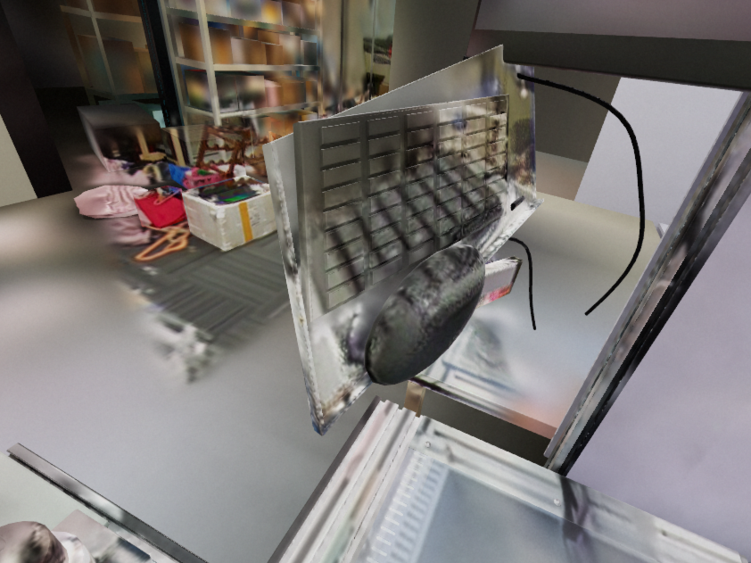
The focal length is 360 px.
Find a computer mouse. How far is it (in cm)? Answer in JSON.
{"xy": [433, 304], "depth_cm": 22.5}
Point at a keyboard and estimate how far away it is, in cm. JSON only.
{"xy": [390, 199], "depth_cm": 22.9}
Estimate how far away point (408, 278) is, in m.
0.232
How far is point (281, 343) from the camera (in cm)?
165.6
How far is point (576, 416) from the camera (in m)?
0.494
